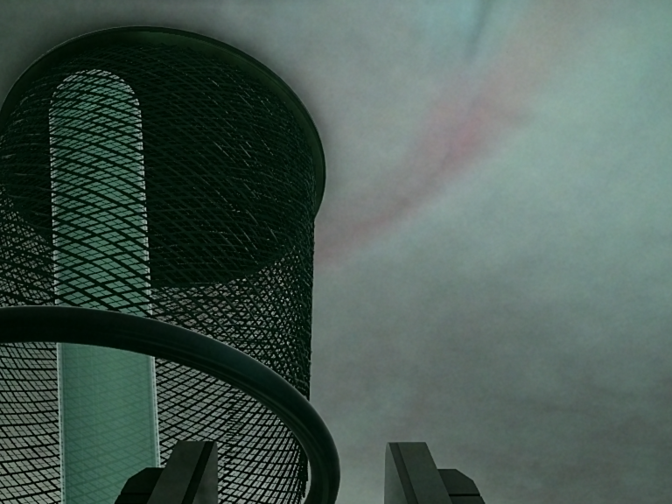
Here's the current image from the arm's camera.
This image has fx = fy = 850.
A string stretched from the spot at pixel x=590, y=69 to the black mesh holder located at x=268, y=170 would measure 0.084 metres.
Ranking the black mesh holder located at x=268, y=170 and the spot at pixel x=350, y=169 by depth, the farther comes out as the spot at pixel x=350, y=169.
The distance from the camera to the spot at pixel x=570, y=199 exceeds that to the spot at pixel x=67, y=162 by 0.075 metres.
Measured from the camera, the spot at pixel x=461, y=31 is 0.198 metres away.
